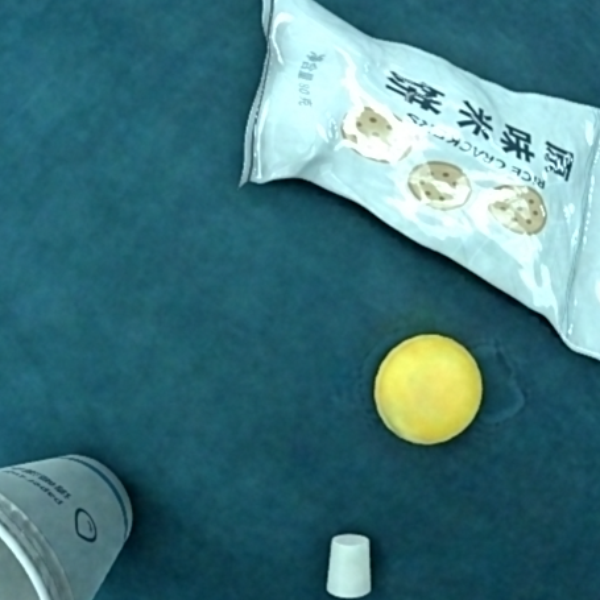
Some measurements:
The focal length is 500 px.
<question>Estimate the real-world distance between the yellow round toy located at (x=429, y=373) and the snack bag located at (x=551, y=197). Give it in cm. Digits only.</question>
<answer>9.2</answer>
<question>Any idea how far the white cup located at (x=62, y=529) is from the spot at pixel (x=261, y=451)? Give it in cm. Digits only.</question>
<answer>9.5</answer>
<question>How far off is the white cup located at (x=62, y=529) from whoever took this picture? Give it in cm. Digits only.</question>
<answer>13.8</answer>
